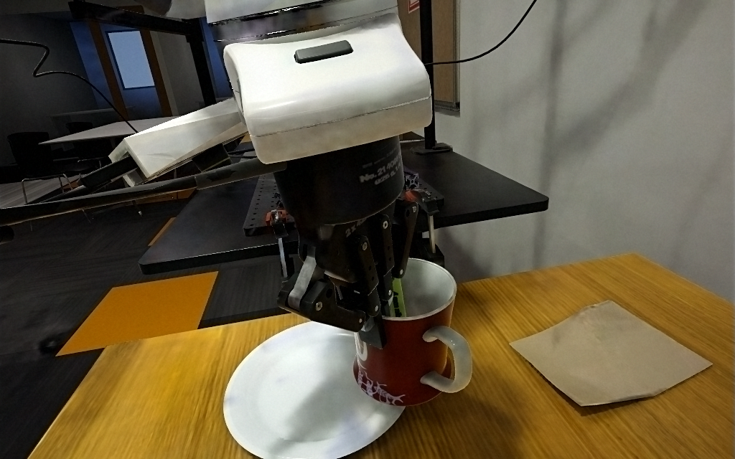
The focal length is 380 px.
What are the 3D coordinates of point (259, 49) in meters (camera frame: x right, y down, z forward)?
(-0.042, -0.070, 0.149)

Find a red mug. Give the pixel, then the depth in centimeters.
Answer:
(413,353), 29.6 centimeters

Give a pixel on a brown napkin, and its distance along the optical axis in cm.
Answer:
[606, 367], 37.4 cm

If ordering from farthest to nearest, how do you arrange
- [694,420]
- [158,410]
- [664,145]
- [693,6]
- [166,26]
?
[166,26]
[664,145]
[693,6]
[158,410]
[694,420]

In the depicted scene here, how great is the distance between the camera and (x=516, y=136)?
3.467 feet

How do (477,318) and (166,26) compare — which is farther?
(166,26)

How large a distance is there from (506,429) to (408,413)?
8.4cm

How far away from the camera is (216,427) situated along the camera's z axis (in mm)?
357

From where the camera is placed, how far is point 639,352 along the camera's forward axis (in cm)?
38.9

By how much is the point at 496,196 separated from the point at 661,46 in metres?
0.364

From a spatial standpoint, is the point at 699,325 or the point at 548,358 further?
the point at 699,325

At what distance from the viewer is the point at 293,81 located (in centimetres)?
12.8

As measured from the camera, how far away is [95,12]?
21.57 inches

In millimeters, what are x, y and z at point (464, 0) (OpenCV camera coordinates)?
(312, -735, 1227)

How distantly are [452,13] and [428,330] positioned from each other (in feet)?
4.340

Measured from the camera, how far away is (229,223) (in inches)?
23.98

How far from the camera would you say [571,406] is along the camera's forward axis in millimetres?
341

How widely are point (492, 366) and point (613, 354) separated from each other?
0.123 m

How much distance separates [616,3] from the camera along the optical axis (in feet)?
2.239
